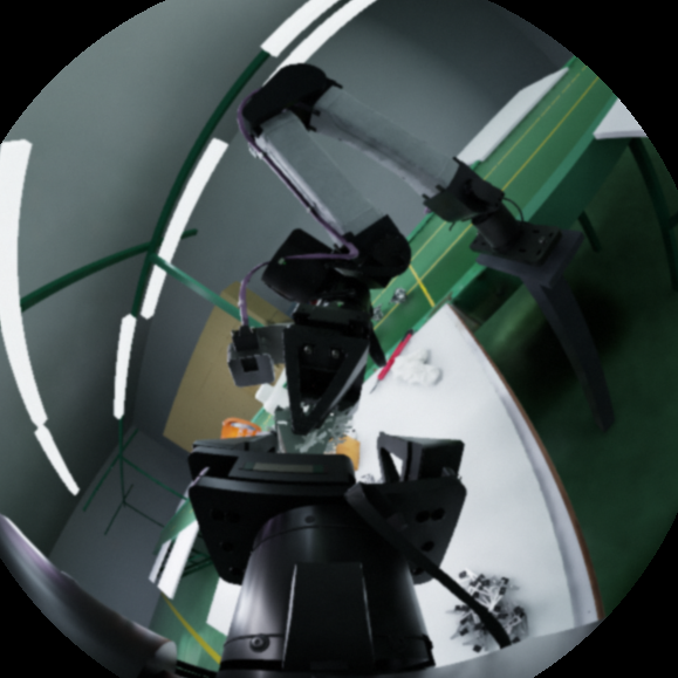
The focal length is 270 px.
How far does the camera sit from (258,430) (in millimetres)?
637

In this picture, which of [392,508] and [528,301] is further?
[528,301]

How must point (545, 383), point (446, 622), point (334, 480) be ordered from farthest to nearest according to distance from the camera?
point (545, 383), point (446, 622), point (334, 480)

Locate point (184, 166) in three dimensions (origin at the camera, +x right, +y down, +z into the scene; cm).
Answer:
(-69.4, -80.5, 90.1)

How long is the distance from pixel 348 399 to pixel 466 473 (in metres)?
0.151

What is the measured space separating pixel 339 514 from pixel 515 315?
4.986ft

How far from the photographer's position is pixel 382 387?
1.669ft

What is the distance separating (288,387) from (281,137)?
0.273m

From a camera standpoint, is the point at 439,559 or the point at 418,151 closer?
the point at 439,559

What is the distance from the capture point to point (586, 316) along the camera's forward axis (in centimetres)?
80.6

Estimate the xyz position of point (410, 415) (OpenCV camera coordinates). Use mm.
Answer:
(109, 114, 382)

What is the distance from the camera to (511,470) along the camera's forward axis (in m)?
0.191

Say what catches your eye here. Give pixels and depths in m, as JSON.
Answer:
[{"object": "white cloth rag", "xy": [401, 365], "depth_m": 0.466}]

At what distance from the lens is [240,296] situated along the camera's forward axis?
0.265 m

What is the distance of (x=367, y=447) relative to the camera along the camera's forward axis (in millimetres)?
420

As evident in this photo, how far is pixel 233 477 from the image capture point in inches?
3.13

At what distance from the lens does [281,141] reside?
0.241m

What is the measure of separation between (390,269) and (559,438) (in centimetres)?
94.2
